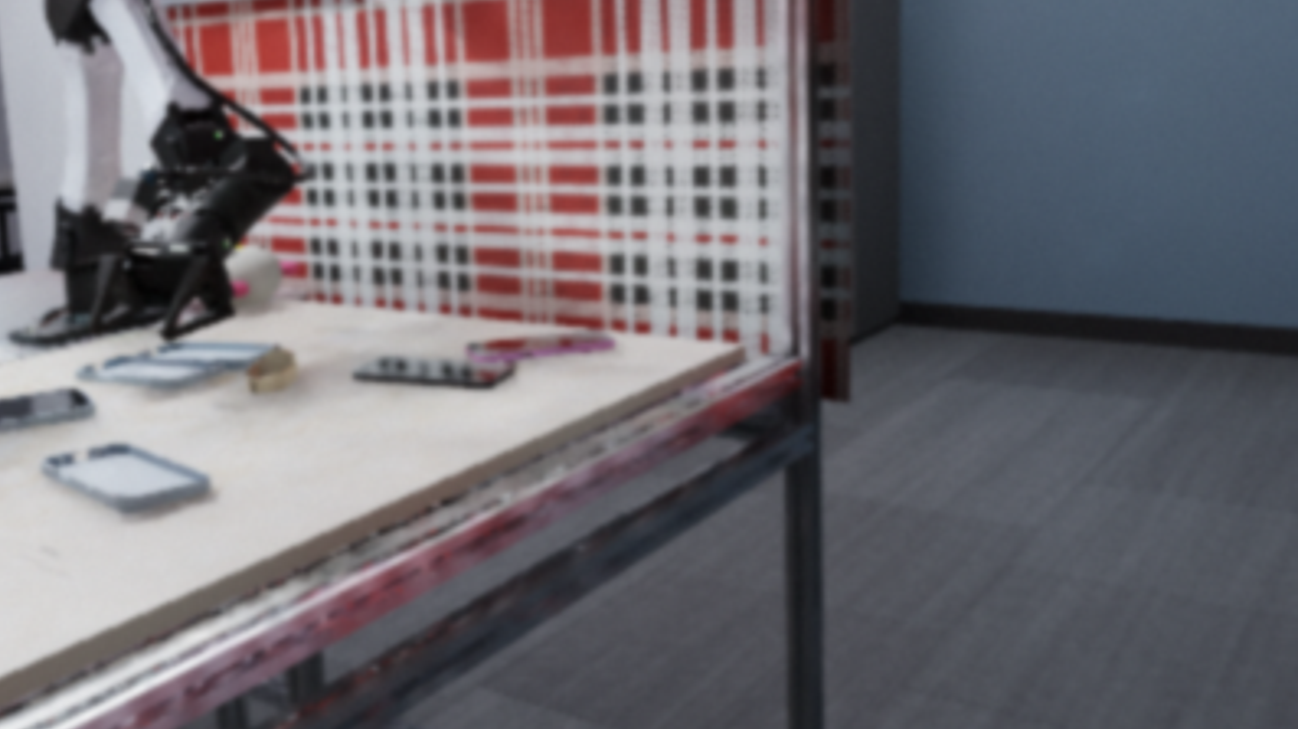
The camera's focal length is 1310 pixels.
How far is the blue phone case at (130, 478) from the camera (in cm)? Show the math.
Physical size: about 12.0 cm
Opposite edges: (52, 478), (208, 478)
Size in the image = 208 - 52 = 156 px
Distance = focal length * physical size / size in the image = 1310 * 12.0 / 156 = 100.8 cm
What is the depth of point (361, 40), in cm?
166.9
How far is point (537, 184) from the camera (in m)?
1.54
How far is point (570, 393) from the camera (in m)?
1.17
